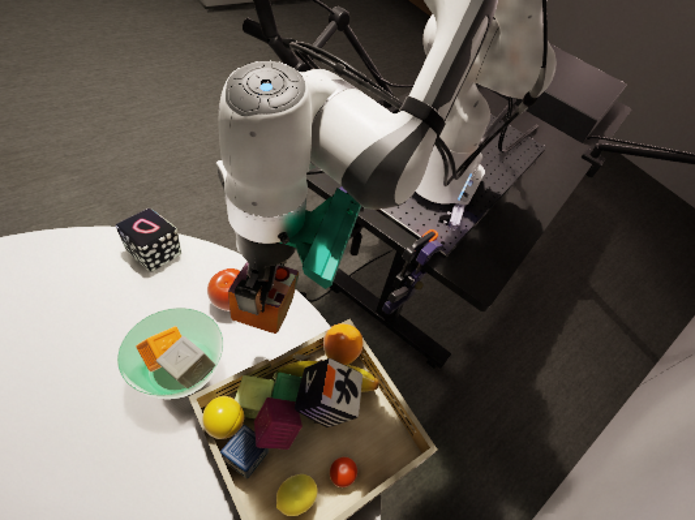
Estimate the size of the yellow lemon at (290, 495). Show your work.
Real size ≈ 5.9 cm
Endpoints: (276, 495), (316, 495)
Size in the image = 316 - 276 = 40 px
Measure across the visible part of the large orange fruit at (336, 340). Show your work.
Real size ≈ 6.9 cm
Endpoints: (324, 335), (360, 350)
Size in the image = sqrt((360 - 324)^2 + (350 - 335)^2) = 39 px
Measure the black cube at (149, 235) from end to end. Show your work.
Real size ≈ 10.8 cm
Endpoints: (136, 213), (165, 263)
Size in the image = sqrt((165 - 136)^2 + (263 - 213)^2) = 58 px
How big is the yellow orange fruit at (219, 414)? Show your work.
Real size ≈ 6.1 cm
Endpoints: (208, 403), (237, 432)
Size in the image = sqrt((237 - 208)^2 + (432 - 403)^2) = 41 px
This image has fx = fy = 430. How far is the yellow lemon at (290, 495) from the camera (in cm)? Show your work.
Distance = focal length * real size / size in the image = 430 * 5.9 / 40 = 63.4 cm
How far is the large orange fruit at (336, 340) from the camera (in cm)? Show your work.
Distance = focal length * real size / size in the image = 430 * 6.9 / 39 = 76.1 cm
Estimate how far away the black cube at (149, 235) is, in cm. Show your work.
Distance = focal length * real size / size in the image = 430 * 10.8 / 58 = 80.1 cm
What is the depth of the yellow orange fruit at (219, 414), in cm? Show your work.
Distance = focal length * real size / size in the image = 430 * 6.1 / 41 = 64.0 cm
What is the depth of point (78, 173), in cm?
188.2
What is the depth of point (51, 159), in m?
1.896
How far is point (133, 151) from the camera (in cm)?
202.8
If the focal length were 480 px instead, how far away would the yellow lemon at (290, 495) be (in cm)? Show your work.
Distance = focal length * real size / size in the image = 480 * 5.9 / 40 = 70.8 cm
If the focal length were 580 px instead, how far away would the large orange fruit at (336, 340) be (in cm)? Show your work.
Distance = focal length * real size / size in the image = 580 * 6.9 / 39 = 102.6 cm
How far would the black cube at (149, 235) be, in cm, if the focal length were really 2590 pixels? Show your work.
Distance = focal length * real size / size in the image = 2590 * 10.8 / 58 = 482.3 cm
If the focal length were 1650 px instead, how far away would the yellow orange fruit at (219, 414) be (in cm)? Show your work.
Distance = focal length * real size / size in the image = 1650 * 6.1 / 41 = 245.5 cm
